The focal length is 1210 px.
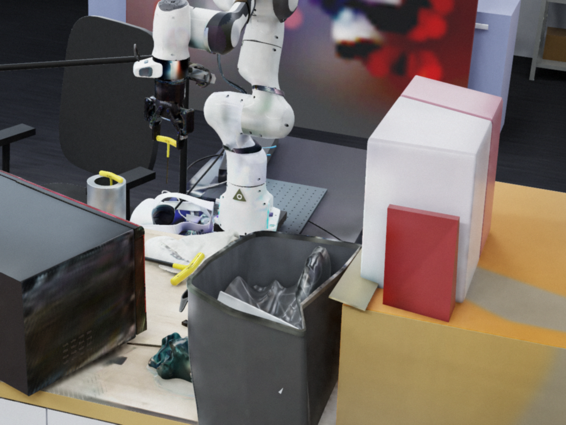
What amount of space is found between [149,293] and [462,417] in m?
0.947

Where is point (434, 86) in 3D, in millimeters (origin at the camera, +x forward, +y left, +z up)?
(2493, -312, 261)

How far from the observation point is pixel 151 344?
8.801 feet

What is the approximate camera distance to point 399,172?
218.4 cm

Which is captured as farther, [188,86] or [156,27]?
[188,86]

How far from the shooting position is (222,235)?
10.193 ft

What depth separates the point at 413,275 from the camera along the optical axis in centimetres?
218.7

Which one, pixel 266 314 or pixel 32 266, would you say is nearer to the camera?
pixel 266 314

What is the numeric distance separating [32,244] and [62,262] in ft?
0.351

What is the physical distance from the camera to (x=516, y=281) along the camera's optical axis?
235.0 centimetres

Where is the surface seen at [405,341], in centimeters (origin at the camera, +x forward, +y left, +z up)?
(221.2, -22.5, -23.6)

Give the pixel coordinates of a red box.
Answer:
(424, 239)

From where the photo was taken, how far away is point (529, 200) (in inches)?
107.28

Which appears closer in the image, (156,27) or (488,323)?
(488,323)

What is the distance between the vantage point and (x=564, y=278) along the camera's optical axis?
7.782 feet

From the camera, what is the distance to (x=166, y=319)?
109.74 inches

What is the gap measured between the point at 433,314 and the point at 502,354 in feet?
0.461

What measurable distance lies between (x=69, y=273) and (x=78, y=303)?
0.256ft
